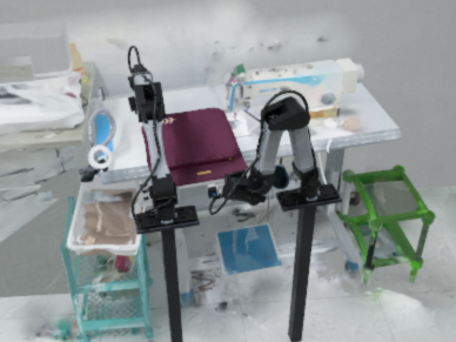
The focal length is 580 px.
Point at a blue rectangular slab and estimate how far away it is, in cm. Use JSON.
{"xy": [246, 254], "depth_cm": 273.8}
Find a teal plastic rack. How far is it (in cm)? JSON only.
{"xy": [85, 322], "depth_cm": 243.7}
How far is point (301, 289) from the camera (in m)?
2.263
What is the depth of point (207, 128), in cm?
225.9
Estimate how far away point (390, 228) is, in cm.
280.7
